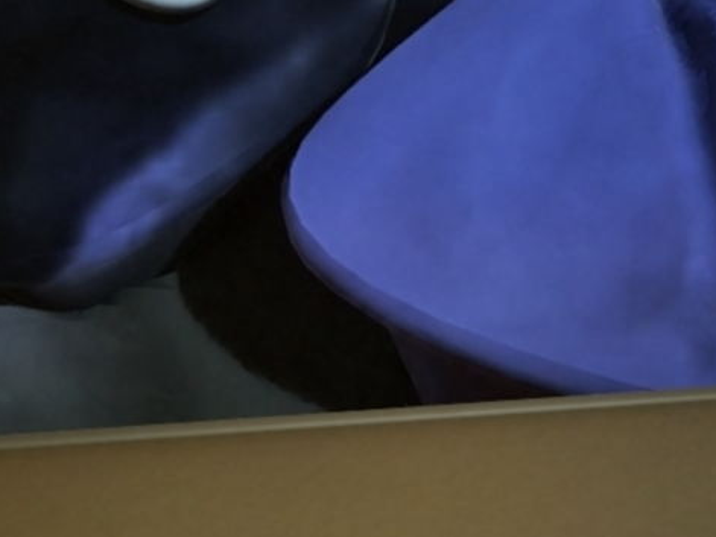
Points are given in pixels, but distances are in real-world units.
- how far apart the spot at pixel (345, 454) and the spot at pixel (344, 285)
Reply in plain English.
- Roughly 0.098 m.
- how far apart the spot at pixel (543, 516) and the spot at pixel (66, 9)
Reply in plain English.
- Roughly 0.194 m.
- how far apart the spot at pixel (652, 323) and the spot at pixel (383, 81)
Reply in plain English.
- Roughly 0.068 m.
